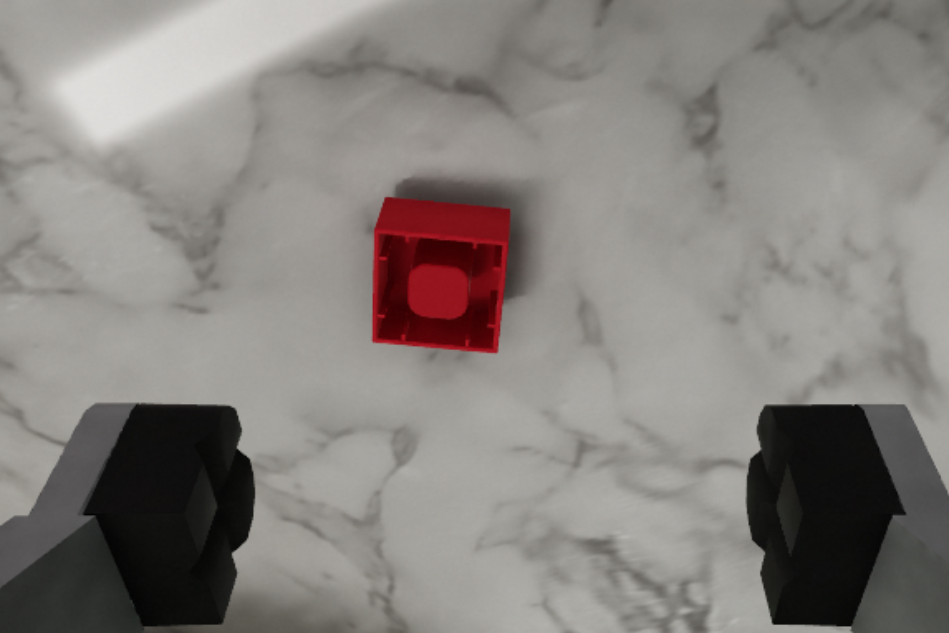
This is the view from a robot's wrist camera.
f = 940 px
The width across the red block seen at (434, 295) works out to 3.2 cm.
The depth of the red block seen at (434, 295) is 23.0 cm.
